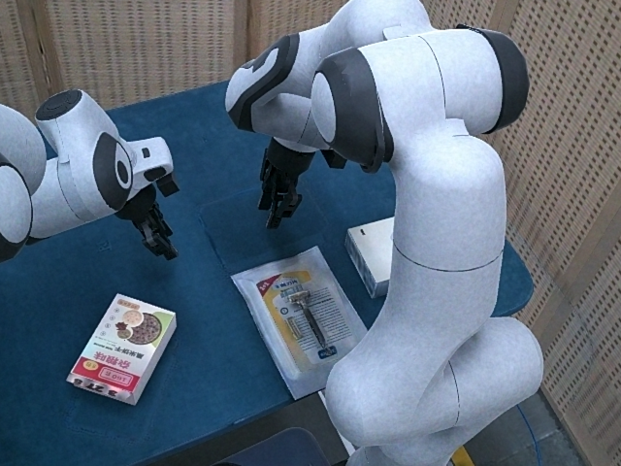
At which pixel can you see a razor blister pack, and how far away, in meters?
[303,308], 1.358 meters

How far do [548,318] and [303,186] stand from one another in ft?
2.63

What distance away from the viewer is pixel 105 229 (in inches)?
57.10

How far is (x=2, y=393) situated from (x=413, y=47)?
2.767 ft

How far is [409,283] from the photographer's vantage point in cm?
80.4

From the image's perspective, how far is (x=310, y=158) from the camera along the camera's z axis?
131.8 centimetres

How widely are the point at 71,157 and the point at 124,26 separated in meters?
1.11

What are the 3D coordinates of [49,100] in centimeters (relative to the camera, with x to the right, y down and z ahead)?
(-35.2, -17.9, 112.4)

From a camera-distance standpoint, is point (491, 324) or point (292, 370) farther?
point (292, 370)

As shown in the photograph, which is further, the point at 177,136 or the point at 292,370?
the point at 177,136

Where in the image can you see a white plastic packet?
(308, 382)

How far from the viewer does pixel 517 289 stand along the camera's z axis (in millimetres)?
1445

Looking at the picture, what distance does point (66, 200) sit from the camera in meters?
1.08

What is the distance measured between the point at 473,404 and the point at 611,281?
3.195 ft

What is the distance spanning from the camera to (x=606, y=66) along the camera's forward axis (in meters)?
1.57

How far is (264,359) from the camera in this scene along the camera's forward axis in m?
1.32

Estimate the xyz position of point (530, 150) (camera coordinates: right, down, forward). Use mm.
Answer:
(504, -188, 1880)

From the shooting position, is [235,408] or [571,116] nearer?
[235,408]

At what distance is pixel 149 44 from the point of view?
83.96 inches
